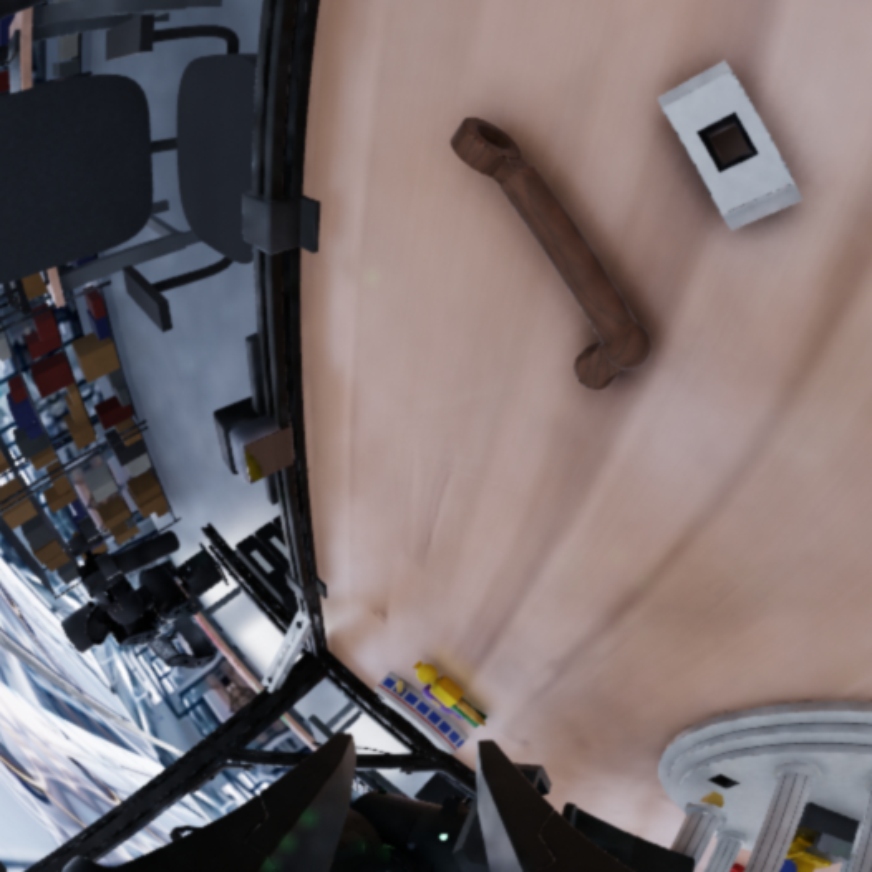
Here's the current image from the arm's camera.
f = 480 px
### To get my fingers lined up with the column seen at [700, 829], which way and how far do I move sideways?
14.1 centimeters to the right.

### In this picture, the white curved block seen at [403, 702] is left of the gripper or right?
Left.

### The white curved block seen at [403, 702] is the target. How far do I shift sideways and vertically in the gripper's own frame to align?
3.8 centimeters to the left and 26.1 centimeters down.

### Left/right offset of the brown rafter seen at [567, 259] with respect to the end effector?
4.4 centimeters to the right.

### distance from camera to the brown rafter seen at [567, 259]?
13.6 centimeters.

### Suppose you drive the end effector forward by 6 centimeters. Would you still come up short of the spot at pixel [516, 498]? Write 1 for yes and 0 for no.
1

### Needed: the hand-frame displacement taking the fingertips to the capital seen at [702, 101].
7.1 centimeters to the right, 16.2 centimeters up and 1.2 centimeters forward.

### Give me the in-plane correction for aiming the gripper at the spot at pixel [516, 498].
4.0 centimeters to the right and 2.7 centimeters up.

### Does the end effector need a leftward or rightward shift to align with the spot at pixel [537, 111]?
Right.

